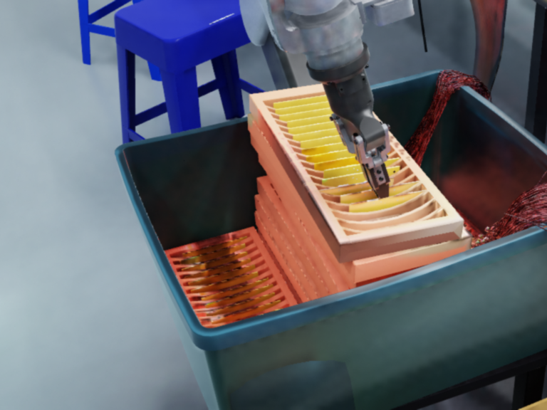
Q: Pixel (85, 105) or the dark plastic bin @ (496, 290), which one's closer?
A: dark plastic bin @ (496, 290)
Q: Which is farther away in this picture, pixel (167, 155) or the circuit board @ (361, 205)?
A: pixel (167, 155)
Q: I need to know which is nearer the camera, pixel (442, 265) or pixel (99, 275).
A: pixel (442, 265)
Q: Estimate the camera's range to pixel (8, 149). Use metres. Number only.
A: 2.44
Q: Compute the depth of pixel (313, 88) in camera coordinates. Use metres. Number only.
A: 1.21
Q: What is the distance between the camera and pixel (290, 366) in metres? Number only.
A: 0.95
